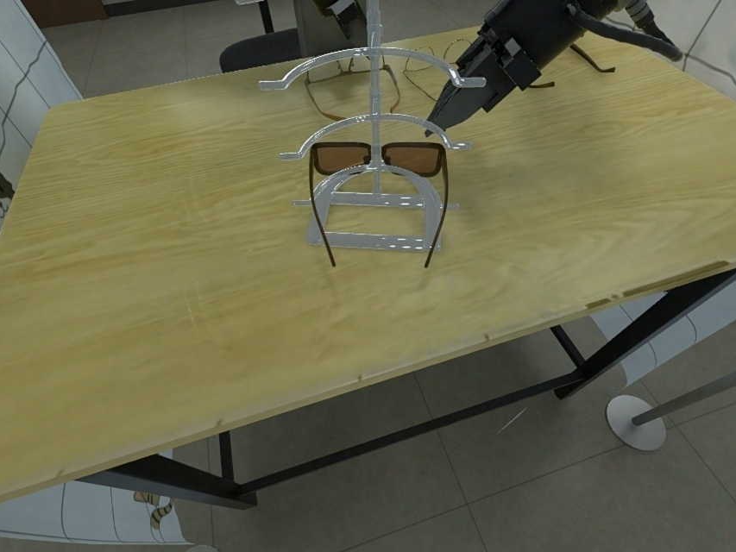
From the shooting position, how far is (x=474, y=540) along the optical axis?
0.840 meters

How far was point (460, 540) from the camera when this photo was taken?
840 mm

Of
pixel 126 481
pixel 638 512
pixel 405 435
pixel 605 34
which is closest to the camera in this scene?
pixel 605 34

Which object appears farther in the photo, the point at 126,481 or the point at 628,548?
the point at 628,548

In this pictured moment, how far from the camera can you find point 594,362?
0.842 meters

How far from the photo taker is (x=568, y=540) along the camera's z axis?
839 mm

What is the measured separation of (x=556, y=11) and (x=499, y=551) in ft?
3.288

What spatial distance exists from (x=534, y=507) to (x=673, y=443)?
413 mm

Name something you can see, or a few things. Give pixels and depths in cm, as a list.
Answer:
- clear plastic display rack (430, 218): 40.7 cm
- brown plastic frame glasses (430, 153): 39.6 cm

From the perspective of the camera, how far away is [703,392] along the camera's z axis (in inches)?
30.21

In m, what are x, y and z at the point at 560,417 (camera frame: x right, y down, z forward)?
(0.517, 0.384, 0.996)

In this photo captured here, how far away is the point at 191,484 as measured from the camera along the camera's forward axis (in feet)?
1.846

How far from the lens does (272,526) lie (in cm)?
85.6

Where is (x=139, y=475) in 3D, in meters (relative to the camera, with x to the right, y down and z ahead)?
(-0.281, 0.245, 0.433)

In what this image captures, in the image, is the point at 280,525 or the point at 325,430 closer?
the point at 280,525

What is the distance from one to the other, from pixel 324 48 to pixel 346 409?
0.868m

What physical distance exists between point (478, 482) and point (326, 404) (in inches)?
17.11

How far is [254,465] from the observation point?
3.059 feet
